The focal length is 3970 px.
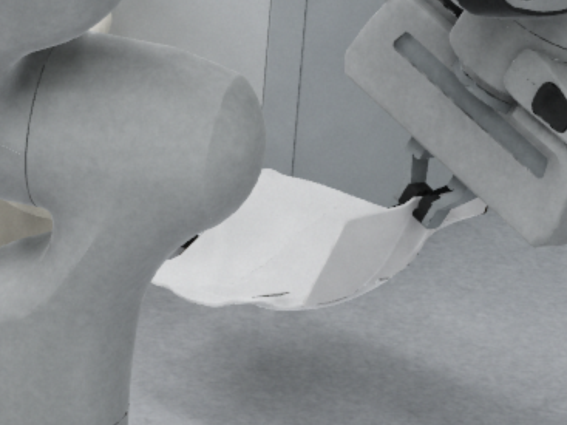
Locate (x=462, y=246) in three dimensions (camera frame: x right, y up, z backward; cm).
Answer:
(13.7, -2.6, -305.1)

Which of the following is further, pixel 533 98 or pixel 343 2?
pixel 343 2

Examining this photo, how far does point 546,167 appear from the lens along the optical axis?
256.8 cm

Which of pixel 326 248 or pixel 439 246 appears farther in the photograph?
pixel 439 246

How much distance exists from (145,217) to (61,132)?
0.071 metres

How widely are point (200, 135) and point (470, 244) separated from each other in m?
0.760

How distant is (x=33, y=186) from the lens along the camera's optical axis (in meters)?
2.356

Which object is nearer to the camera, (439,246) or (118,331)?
(118,331)

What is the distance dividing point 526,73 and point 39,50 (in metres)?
0.394

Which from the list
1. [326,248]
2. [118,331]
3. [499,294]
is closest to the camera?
[118,331]

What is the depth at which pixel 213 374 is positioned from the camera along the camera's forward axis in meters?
2.833

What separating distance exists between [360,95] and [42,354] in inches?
25.19

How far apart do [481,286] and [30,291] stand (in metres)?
0.676

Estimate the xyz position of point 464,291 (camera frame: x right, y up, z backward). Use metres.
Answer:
(0.135, -0.059, -2.982)

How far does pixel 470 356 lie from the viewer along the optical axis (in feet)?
9.477

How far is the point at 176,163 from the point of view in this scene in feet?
7.622

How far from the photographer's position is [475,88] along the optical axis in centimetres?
257.8

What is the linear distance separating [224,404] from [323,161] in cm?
26.0

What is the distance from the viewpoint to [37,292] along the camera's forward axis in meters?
2.382

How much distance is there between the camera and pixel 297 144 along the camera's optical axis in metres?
2.945

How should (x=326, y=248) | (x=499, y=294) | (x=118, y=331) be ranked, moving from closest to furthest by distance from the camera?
1. (x=118, y=331)
2. (x=326, y=248)
3. (x=499, y=294)

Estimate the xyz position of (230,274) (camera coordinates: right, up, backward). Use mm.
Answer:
(-36, -43, -2756)

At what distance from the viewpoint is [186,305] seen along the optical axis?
292.7 cm
